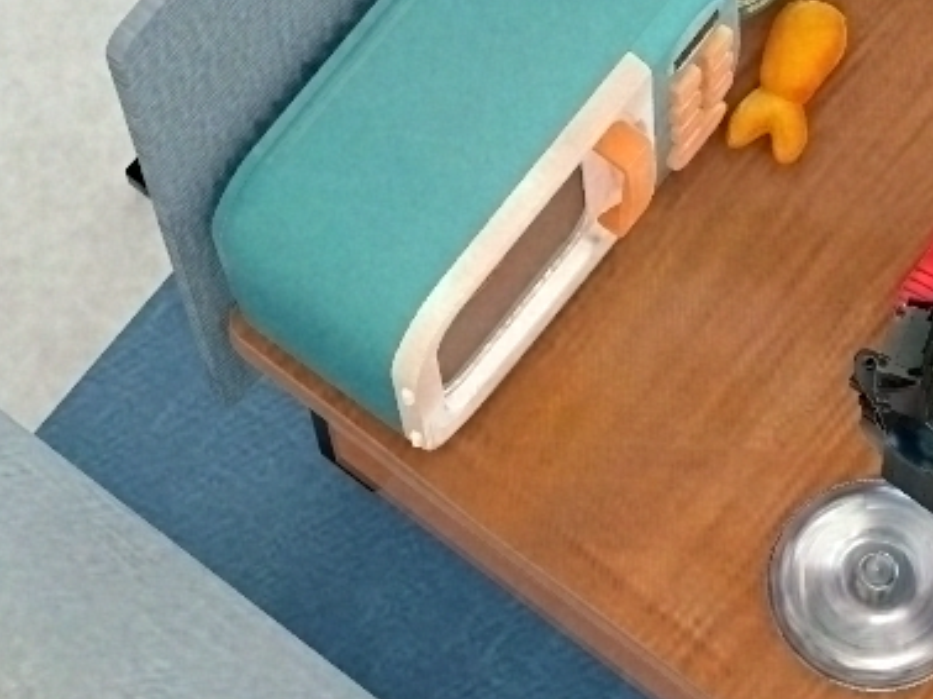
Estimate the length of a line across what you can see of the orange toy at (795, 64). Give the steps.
True size: about 6.3 cm
Endpoints: (767, 133), (821, 2)
Apparent size = sqrt((821 - 767)^2 + (133 - 2)^2) = 142 px
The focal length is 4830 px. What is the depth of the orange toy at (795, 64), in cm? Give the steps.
Depth = focal length * true size / apparent size = 4830 * 6.3 / 142 = 214.3 cm
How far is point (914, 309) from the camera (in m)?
1.899
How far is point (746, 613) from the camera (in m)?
2.072
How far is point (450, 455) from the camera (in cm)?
210.4
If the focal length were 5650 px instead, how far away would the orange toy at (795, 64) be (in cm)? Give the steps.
Depth = focal length * true size / apparent size = 5650 * 6.3 / 142 = 250.7 cm
